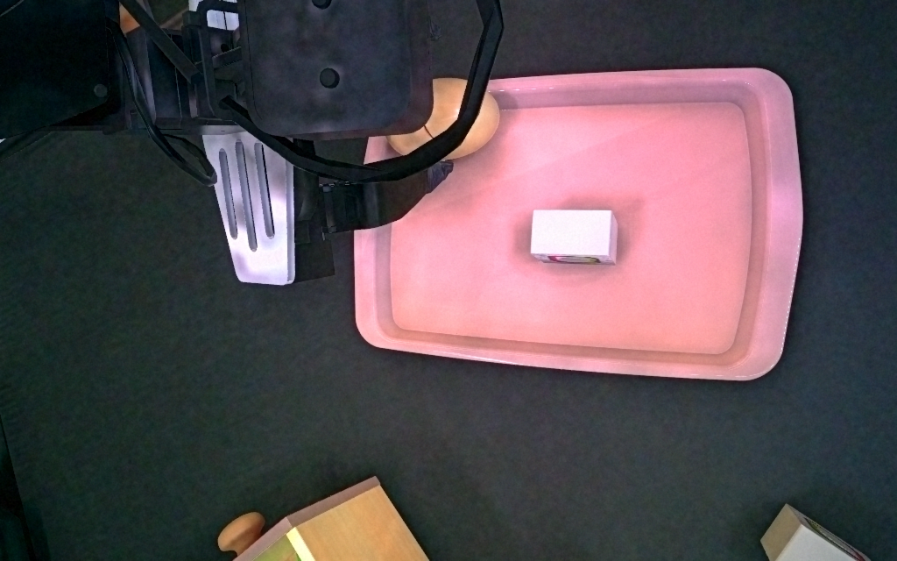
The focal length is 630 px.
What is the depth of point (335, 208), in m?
0.26
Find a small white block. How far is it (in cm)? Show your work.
Location: (582, 244)
Endpoints: (531, 235), (617, 237)
Size in the image = sqrt((617 - 531)^2 + (237 - 235)^2) = 86 px
Physical size: about 4.3 cm
Depth = focal length * physical size / size in the image = 630 * 4.3 / 86 = 31.5 cm
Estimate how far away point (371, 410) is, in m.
0.36
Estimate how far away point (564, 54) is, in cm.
34.6
